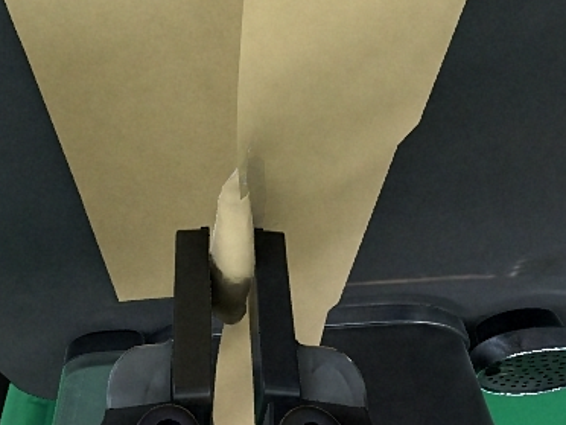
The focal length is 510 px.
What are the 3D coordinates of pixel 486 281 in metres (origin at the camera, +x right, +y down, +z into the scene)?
(0.139, 0.044, 0.405)

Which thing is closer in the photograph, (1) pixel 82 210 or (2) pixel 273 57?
(2) pixel 273 57

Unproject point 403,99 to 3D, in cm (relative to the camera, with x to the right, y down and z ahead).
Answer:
(3.1, -3.0, 13.9)

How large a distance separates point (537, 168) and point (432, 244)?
0.08m

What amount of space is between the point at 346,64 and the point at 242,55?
0.108 ft

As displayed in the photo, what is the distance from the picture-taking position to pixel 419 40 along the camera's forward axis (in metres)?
0.12

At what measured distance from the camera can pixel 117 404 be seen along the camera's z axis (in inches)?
3.73

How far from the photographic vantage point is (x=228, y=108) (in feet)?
0.79

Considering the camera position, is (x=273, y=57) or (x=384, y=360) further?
(x=384, y=360)

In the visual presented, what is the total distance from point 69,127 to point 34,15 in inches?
2.46

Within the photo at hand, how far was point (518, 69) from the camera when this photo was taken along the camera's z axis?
248mm

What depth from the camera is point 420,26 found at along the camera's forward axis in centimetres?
11.7

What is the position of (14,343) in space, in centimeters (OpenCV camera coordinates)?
(-23.2, 11.2, 42.8)

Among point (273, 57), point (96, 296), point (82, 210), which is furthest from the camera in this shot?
point (96, 296)

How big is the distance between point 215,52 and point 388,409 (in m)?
0.28

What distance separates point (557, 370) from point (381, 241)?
0.20m

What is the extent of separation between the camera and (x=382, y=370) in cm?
39.5

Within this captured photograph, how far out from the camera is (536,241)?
36.8 centimetres

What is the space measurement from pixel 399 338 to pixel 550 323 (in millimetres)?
117

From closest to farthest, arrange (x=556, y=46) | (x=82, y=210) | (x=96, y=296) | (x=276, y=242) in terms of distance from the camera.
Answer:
(x=276, y=242) → (x=556, y=46) → (x=82, y=210) → (x=96, y=296)

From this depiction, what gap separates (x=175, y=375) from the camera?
0.316ft

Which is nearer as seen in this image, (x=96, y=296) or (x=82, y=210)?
(x=82, y=210)

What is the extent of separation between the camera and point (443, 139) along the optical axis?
280 millimetres
